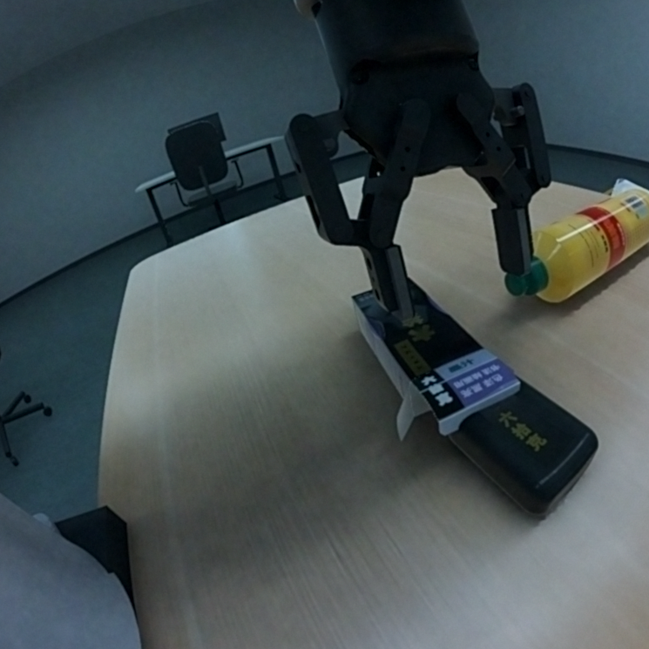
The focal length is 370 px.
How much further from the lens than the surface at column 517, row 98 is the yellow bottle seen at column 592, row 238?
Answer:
8.0 cm.
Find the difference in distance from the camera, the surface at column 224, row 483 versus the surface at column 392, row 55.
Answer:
8.3 cm.
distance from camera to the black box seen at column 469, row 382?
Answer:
17.6 cm.
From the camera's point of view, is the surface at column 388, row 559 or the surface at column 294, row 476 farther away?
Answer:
The surface at column 294, row 476.
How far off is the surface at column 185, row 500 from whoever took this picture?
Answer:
19.5 cm.
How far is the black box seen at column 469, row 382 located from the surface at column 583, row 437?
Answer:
6.6 cm.
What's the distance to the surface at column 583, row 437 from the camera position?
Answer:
13.6 cm.
